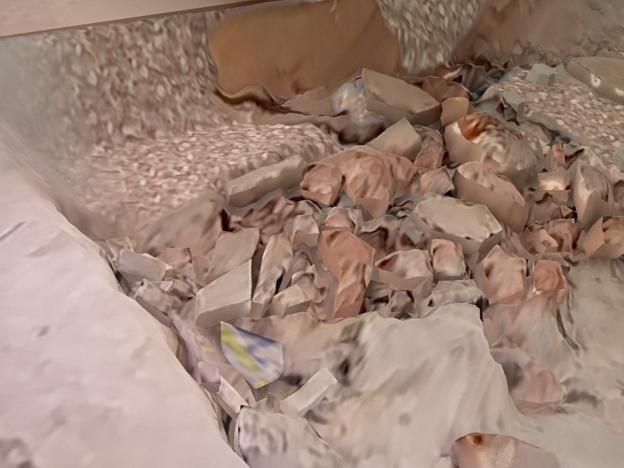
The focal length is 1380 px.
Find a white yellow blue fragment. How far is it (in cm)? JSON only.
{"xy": [262, 362], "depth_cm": 78.7}
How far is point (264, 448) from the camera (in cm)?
71.5
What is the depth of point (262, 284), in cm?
83.7
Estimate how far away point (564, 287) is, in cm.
86.5
